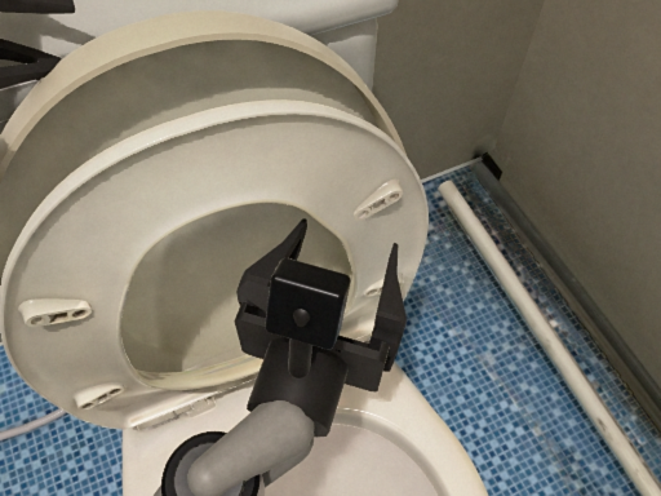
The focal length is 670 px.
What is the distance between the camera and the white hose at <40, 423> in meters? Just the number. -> 1.093
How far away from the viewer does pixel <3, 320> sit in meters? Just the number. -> 0.450
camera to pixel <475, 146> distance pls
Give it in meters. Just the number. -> 1.359
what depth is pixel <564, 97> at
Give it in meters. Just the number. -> 1.126
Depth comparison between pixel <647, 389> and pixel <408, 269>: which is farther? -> pixel <647, 389>
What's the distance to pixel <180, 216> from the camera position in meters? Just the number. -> 0.421
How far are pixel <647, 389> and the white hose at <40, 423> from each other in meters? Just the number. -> 1.012
